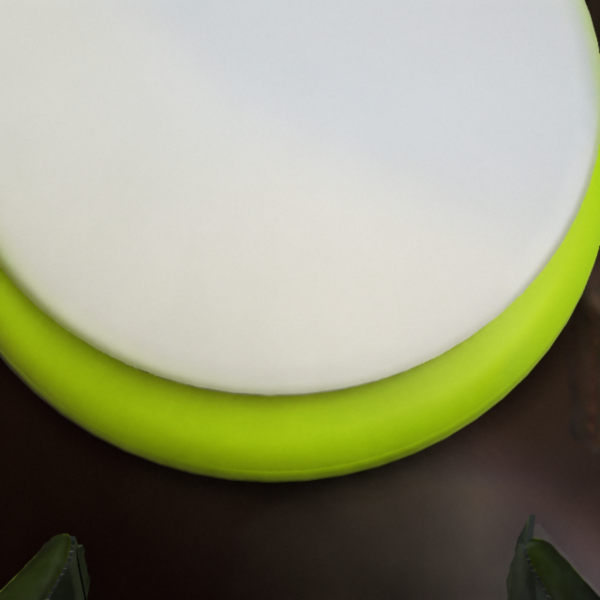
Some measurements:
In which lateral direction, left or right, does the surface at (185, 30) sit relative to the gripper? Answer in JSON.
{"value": "left"}
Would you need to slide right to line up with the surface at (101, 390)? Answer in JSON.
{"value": false}
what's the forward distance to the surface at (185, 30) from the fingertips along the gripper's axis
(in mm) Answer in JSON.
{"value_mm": 63}
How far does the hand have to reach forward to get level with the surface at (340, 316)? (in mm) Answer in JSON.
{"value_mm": 27}
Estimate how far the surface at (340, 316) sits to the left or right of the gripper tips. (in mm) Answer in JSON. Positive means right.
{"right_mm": 6}
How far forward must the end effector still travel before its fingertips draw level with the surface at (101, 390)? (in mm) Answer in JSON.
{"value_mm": 26}
